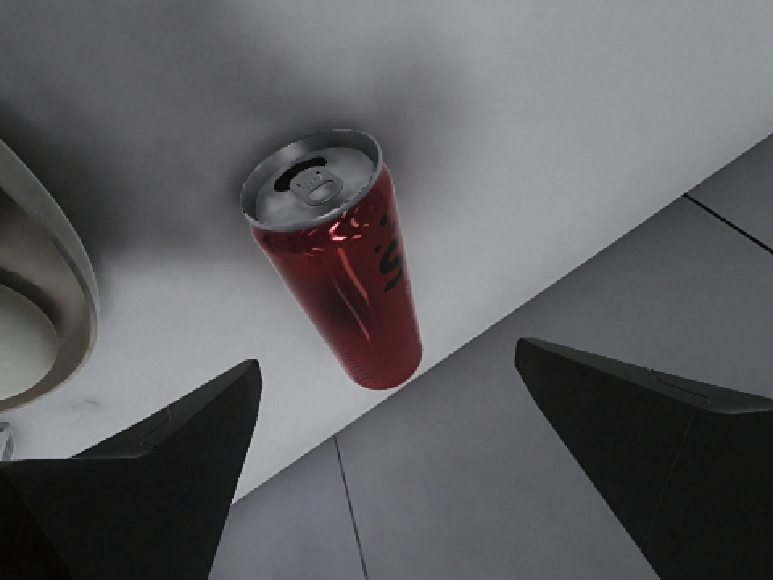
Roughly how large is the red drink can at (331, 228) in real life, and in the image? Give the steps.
Actual span ≈ 14.3 cm
Endpoints: (295, 140), (396, 386)
Span in the image = √((396 − 295)² + (386 − 140)²) = 266 px
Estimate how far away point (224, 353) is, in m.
0.235
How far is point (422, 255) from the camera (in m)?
0.207
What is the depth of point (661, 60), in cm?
14.7
